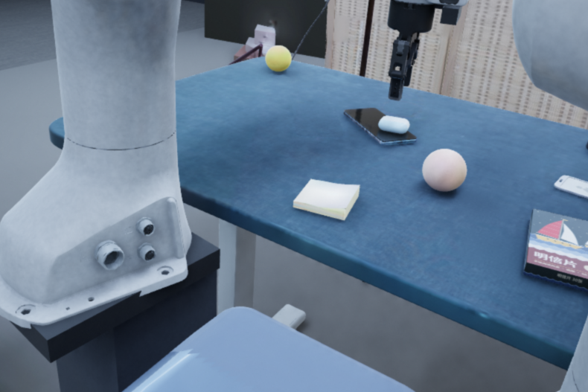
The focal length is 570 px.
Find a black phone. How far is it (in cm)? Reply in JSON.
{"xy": [369, 121], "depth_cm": 107.2}
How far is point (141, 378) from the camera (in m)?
0.457
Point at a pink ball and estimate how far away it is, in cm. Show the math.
Location: (440, 169)
Endpoints: (422, 169), (466, 169)
Span in pixels = 466 − 422 = 44 px
Physical span ≈ 6.3 cm
Depth = focal length × physical span ÷ span in pixels = 570 × 6.3 ÷ 44 = 81.6 cm
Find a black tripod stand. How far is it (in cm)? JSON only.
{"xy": [366, 43], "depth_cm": 173.4}
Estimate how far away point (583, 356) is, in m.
0.295
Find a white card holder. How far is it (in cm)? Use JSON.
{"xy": [575, 187], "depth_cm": 87.8}
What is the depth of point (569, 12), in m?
0.228
